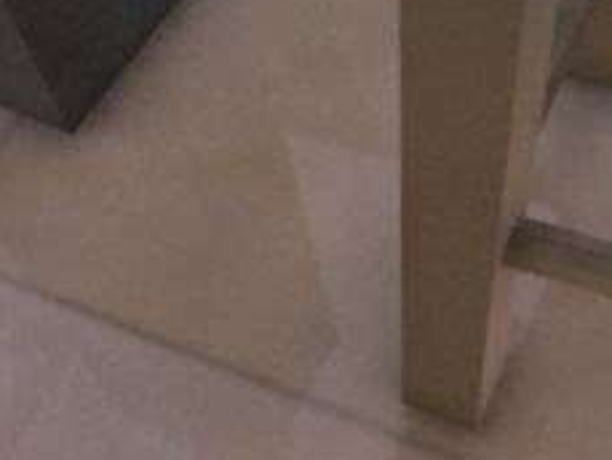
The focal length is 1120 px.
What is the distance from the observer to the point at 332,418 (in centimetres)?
42.0

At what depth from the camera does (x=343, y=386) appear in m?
0.427

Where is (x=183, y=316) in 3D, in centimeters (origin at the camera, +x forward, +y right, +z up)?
(45.4, -5.0, -3.5)

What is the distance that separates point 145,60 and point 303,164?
105mm

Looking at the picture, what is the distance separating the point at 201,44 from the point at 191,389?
18.2 centimetres

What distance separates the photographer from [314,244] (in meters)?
0.464

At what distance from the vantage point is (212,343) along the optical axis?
445mm

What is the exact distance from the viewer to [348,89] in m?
0.506

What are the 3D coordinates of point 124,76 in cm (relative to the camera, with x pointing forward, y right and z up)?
(53.3, -8.7, 7.4)

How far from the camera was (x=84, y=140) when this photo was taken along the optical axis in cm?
51.4

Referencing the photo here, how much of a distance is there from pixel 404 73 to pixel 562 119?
222 mm

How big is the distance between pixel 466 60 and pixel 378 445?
191mm

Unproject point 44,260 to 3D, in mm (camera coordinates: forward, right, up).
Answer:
(480, -114, -14)

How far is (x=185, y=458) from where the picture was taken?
1.376ft

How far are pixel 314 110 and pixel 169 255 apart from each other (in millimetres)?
94

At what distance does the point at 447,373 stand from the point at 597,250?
8.4cm

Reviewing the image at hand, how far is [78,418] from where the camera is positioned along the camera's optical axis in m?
0.435

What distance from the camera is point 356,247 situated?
0.460 meters
